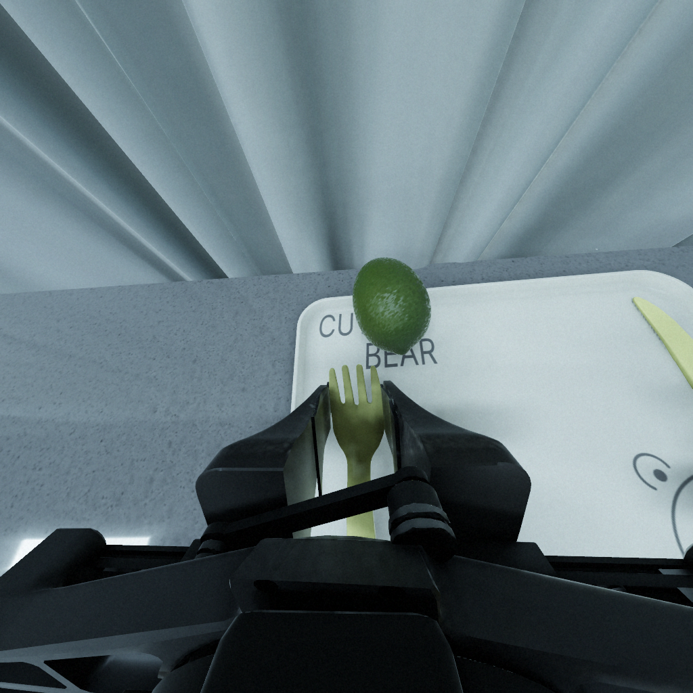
Say the depth of the light yellow knife at (676, 342).
[A] 34 cm
[B] 18 cm
-> [B]
Find which of the light yellow fork at (365, 430) and the dark green fruit at (386, 319) lies farther from the camera.
[A] the light yellow fork
[B] the dark green fruit
-> [B]
Estimate how far from the lens pixel (643, 532) is.
[A] 6 cm
[B] 13 cm
[C] 3 cm
[D] 28 cm
-> [B]
checking depth order, pixel (581, 548) or pixel (287, 313) nearer the camera?
[A] pixel (581, 548)
[B] pixel (287, 313)
-> [A]
Out of pixel (669, 539) and pixel (578, 333), which one is the farther away?
[A] pixel (578, 333)
[B] pixel (669, 539)
-> [A]
is pixel (634, 292) behind pixel (679, 442) depth-wise
[A] No
[B] Yes
-> [B]
